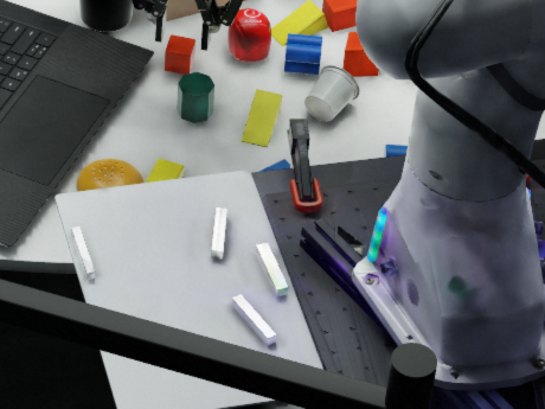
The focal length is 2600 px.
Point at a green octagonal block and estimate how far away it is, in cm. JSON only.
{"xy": [196, 98], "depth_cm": 283.6}
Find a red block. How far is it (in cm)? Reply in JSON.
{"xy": [183, 51], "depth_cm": 290.3}
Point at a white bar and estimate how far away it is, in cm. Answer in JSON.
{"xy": [218, 215], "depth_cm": 252.4}
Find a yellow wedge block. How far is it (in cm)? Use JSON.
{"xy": [265, 113], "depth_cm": 285.2}
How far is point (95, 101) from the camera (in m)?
2.860
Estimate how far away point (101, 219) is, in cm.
252.9
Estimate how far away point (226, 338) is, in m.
2.421
